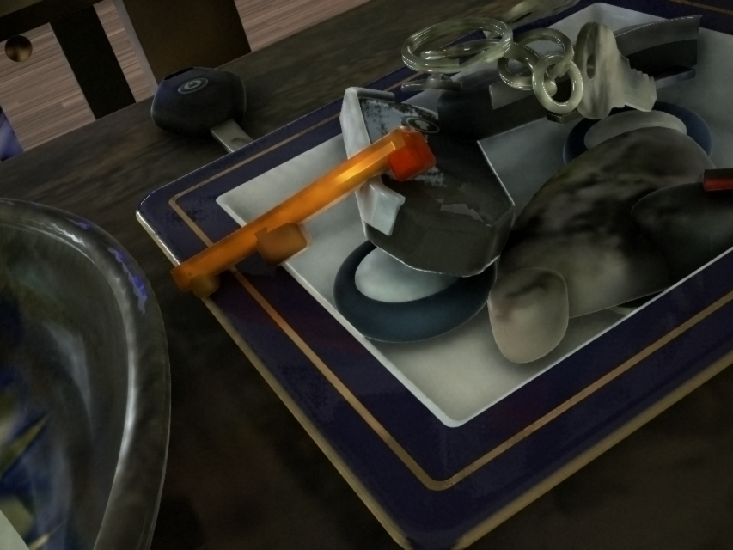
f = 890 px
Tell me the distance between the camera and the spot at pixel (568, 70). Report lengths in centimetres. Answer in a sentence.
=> The estimated depth of the spot at pixel (568, 70) from the camera is 17.7cm.
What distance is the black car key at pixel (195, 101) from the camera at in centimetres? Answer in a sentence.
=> The black car key at pixel (195, 101) is at a depth of 31.4cm.
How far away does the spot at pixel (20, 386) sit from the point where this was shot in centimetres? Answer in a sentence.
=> Judging by eye, the spot at pixel (20, 386) is 19.3cm from the camera.
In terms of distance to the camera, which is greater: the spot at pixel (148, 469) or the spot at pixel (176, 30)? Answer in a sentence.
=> Given the spot at pixel (148, 469) and the spot at pixel (176, 30), the farther one from the lens is the spot at pixel (176, 30).
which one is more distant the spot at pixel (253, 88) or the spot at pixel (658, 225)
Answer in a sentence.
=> As for the spot at pixel (253, 88) and the spot at pixel (658, 225), the farther away is the spot at pixel (253, 88).
